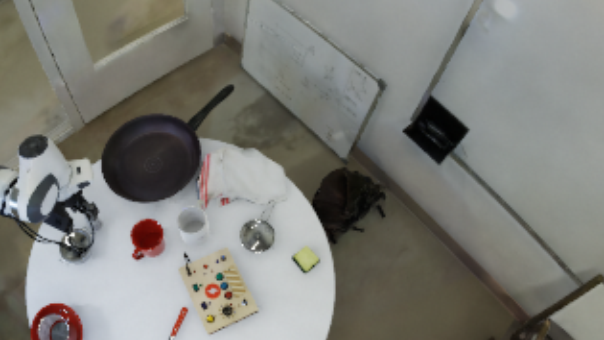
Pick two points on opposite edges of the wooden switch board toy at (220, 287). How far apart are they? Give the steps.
Real span ≈ 14.6 cm
Edges: (192, 301), (241, 277)
Apparent span = √((241 − 192)² + (301 − 277)²) = 55 px
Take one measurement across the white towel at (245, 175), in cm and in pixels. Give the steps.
Real span ≈ 26.0 cm
Edges: (197, 180), (283, 172)
Apparent span = √((283 − 197)² + (180 − 172)²) = 86 px
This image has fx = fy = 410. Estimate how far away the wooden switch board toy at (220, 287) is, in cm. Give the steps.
Distance from the camera = focal length × real span ÷ apparent span = 410 × 14.6 ÷ 55 = 108.8 cm
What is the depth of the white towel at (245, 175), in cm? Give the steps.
Distance from the camera = focal length × real span ÷ apparent span = 410 × 26.0 ÷ 86 = 124.0 cm
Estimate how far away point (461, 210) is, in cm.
180.3
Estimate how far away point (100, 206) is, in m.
1.13
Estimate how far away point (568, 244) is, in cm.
138.4
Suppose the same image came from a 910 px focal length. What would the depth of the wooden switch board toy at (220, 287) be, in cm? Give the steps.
Distance from the camera = focal length × real span ÷ apparent span = 910 × 14.6 ÷ 55 = 241.6 cm
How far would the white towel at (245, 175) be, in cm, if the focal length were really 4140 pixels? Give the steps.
Distance from the camera = focal length × real span ÷ apparent span = 4140 × 26.0 ÷ 86 = 1251.6 cm
